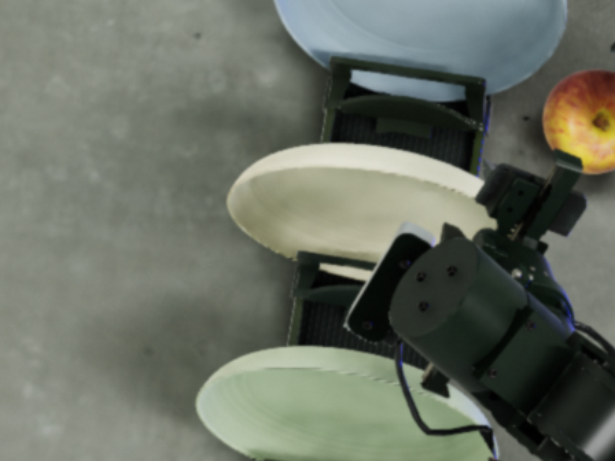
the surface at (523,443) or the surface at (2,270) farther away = the surface at (2,270)
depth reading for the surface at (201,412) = 5.2 ft
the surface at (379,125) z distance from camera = 5.5 ft
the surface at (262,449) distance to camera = 5.4 ft
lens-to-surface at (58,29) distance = 5.6 ft
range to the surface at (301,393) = 5.2 ft
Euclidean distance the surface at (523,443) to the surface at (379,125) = 1.5 ft
